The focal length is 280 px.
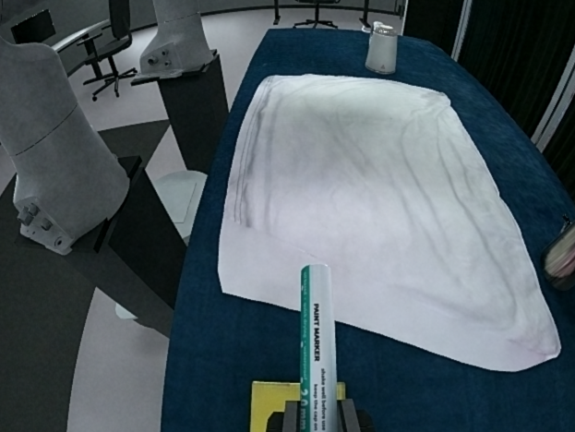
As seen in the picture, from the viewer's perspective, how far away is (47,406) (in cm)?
66.5

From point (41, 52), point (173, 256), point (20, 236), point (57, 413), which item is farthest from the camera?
point (57, 413)

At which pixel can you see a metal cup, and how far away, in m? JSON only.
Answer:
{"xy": [572, 258], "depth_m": 0.193}

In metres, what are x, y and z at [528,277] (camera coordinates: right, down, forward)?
(0.283, 0.069, 0.238)

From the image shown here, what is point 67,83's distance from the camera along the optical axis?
8.91 inches

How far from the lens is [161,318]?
1.775 feet

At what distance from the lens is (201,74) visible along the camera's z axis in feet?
2.031

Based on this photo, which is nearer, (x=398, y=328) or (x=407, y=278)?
(x=398, y=328)

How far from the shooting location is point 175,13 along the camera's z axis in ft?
1.644

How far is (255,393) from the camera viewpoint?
179mm

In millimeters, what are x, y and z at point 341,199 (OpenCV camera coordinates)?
(62, -19, 320)

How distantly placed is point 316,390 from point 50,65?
0.357 meters

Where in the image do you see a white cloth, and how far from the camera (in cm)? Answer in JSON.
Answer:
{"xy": [345, 159], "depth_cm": 36.7}

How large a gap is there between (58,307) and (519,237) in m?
1.586

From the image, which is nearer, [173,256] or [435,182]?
[435,182]

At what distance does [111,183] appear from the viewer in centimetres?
31.7

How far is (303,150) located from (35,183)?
351mm

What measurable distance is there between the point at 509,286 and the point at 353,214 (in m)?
0.202

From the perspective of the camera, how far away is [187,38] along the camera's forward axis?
22.01 inches
